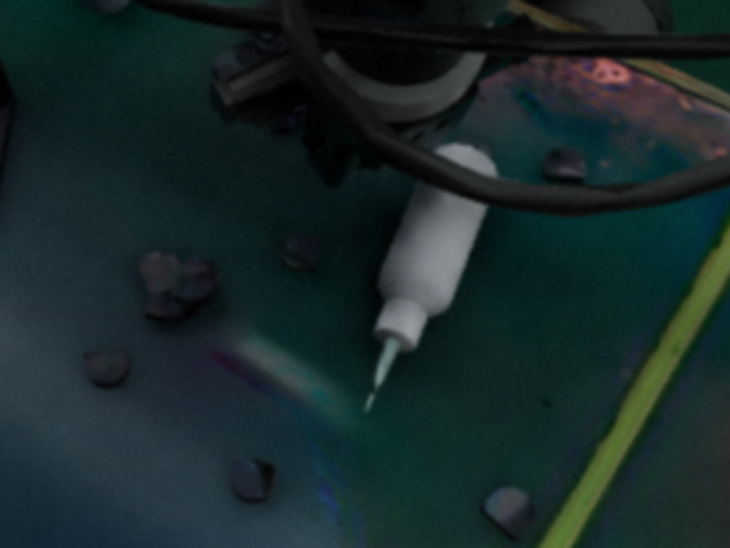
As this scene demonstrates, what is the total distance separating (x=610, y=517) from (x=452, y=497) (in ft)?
0.201

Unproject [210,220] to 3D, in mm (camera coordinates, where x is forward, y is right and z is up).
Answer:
(406, -73, 24)

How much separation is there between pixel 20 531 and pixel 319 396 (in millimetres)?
134

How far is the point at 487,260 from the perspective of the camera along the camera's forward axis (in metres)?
0.400

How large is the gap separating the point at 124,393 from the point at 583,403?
193 mm

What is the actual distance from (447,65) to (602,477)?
0.578ft

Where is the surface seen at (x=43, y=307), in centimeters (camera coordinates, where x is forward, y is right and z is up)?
(37.8, -14.6, -1.5)

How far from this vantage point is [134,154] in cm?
42.4

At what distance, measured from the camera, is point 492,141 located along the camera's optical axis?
0.435 m

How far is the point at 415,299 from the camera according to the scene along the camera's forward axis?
0.360 metres

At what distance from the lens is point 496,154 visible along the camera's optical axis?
43.1cm

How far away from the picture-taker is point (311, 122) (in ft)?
1.121

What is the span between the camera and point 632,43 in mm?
224

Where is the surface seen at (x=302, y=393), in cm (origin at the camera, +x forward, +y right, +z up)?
(36.3, -2.7, -5.1)

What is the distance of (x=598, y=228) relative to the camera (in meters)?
0.411

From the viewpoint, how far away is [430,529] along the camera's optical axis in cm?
33.5
